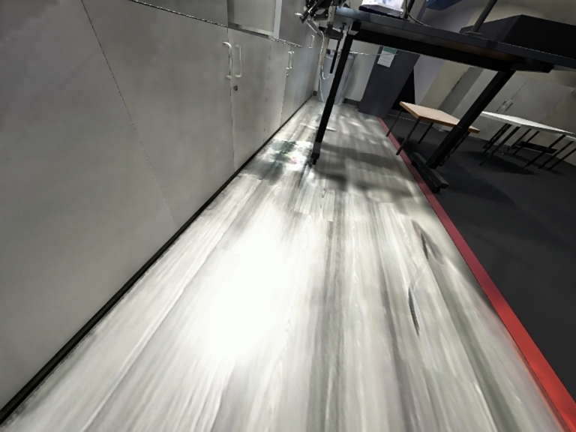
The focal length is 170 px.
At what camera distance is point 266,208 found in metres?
0.862

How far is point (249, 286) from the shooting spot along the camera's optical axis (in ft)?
1.884

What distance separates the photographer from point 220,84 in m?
0.656

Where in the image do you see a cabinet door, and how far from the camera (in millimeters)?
(309, 29), 1758 millimeters

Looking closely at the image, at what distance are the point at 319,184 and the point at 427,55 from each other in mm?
927

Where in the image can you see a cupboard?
(244, 55)

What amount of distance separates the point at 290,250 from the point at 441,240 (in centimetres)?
81.6

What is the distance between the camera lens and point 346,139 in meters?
1.856

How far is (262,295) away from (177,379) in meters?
0.261

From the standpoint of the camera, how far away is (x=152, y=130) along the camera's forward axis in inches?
17.67

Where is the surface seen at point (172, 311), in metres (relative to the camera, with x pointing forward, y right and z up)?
(0.488, -0.322, -0.267)

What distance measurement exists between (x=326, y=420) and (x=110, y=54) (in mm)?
868

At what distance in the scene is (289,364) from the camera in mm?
449

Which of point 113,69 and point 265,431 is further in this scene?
point 265,431

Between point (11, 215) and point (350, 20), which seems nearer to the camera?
point (11, 215)

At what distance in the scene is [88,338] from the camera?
420 mm

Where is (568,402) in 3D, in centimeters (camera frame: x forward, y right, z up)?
(48.8, 78.4, -52.0)

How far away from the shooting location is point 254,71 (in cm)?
88.8

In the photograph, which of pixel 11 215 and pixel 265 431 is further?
pixel 265 431
